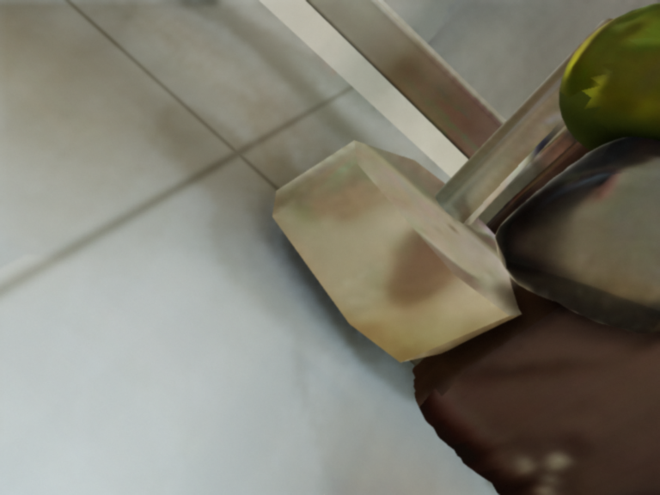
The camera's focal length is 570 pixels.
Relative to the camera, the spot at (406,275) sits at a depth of 29.5 centimeters.
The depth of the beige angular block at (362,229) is 31.2 centimeters.
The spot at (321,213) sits 32.8 centimeters from the camera.
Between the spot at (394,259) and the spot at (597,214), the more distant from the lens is the spot at (394,259).
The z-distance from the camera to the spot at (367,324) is 30.7 centimeters.
